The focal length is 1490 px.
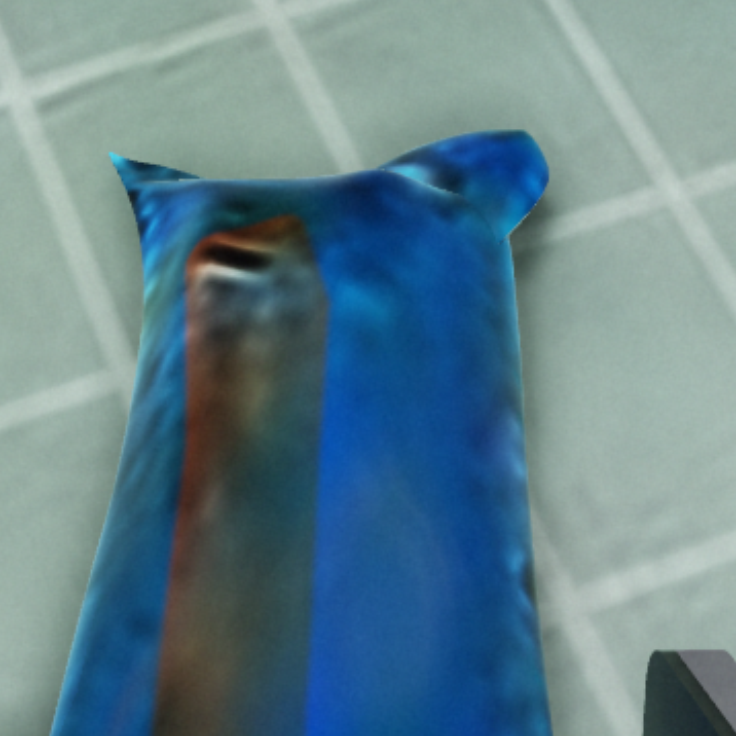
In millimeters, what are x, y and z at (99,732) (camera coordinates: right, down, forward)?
(-28, 38, 153)

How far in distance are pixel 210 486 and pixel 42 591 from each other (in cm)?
3.0

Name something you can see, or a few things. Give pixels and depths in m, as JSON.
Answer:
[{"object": "blue pouch", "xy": [338, 599], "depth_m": 0.156}]

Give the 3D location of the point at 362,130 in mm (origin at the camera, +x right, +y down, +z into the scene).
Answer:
(-1, -33, 210)

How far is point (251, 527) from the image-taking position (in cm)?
15.8

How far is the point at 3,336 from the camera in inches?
7.55

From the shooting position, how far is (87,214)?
0.660 feet

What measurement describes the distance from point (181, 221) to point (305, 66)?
41 millimetres

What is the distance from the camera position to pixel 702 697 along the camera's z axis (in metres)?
0.136

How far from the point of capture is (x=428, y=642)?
15.5cm

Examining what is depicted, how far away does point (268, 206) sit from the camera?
7.10 inches

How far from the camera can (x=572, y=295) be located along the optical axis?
0.654ft

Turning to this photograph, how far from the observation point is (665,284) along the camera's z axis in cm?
20.1

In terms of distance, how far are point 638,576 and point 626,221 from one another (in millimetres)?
51
